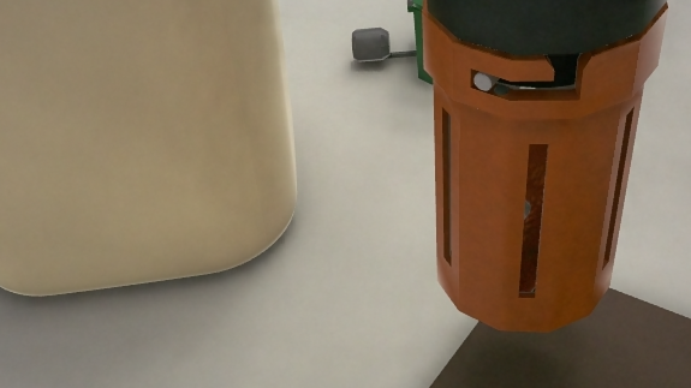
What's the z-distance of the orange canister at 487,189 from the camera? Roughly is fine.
32cm
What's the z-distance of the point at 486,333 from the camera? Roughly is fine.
43cm
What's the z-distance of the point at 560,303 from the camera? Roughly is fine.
35cm
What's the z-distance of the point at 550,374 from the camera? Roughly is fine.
41cm
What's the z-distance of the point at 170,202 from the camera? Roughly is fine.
45cm
